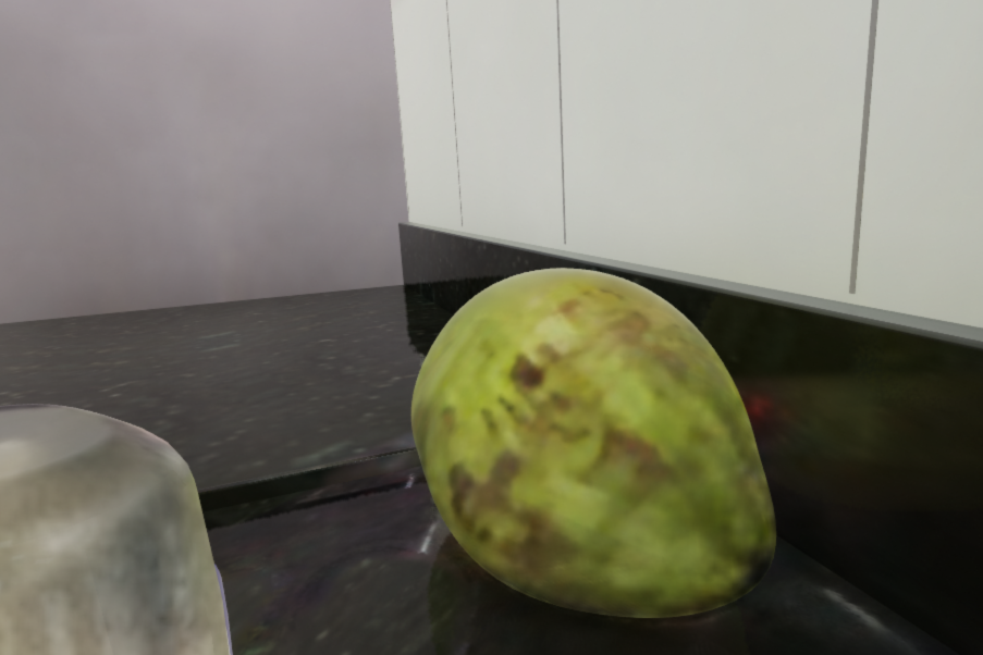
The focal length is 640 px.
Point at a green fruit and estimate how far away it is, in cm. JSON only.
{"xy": [652, 472], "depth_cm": 24.1}
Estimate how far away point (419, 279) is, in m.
1.045
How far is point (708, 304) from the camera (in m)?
0.377
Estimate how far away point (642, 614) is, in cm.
25.7
